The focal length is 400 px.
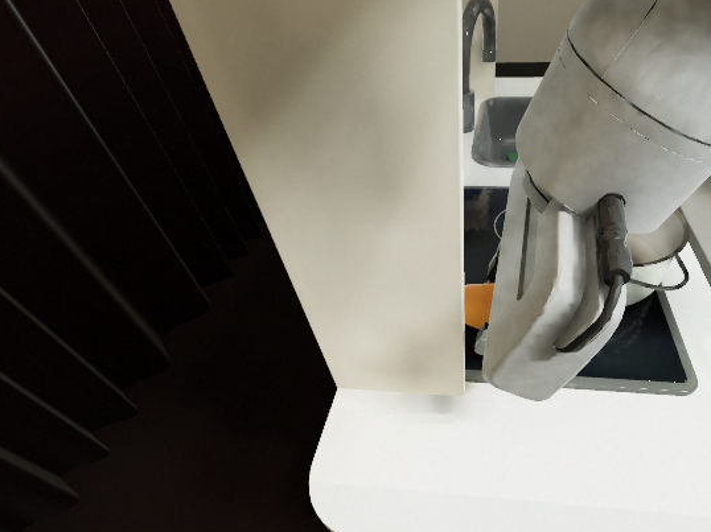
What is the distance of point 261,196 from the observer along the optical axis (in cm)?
19.7

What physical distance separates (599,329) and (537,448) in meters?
0.12

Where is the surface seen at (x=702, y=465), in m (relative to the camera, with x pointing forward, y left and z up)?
(0.172, -0.205, -0.116)

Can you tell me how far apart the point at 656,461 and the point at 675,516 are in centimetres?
3.2

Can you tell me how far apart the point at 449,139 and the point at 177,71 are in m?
1.26

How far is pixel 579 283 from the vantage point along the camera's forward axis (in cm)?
14.1

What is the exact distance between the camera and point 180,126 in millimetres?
1246

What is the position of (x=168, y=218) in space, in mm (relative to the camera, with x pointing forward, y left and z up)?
(1252, 443, 90)

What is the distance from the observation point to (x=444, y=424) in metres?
0.24

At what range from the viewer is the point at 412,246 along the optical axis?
188 millimetres

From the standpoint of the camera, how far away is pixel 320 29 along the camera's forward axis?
0.15m

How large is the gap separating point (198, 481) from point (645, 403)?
87.8 centimetres

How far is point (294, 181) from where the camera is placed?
0.19 m

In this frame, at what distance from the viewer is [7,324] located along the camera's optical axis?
0.84 m

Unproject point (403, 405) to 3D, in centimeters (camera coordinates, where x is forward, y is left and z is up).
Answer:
(25.7, -3.8, -9.8)

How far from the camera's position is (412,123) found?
0.16 metres
